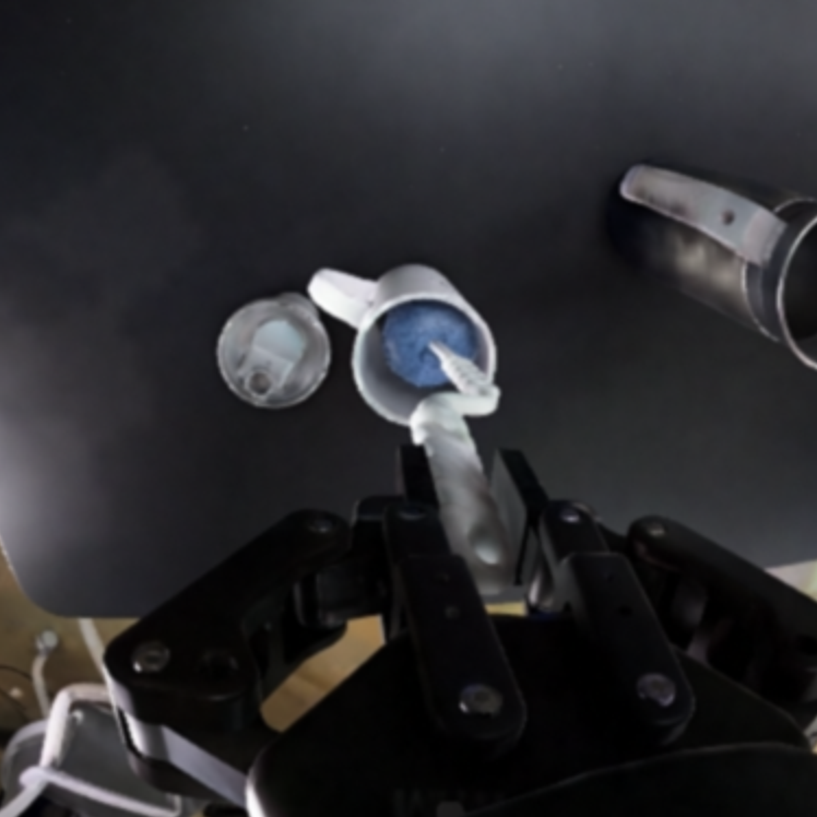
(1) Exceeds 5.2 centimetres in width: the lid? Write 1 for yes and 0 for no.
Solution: 1
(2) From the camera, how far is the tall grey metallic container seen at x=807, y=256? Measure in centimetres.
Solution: Roughly 31.1 centimetres
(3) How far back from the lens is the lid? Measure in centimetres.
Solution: Roughly 49.9 centimetres
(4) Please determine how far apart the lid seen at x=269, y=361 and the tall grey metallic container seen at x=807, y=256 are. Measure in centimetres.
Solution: Roughly 39.6 centimetres
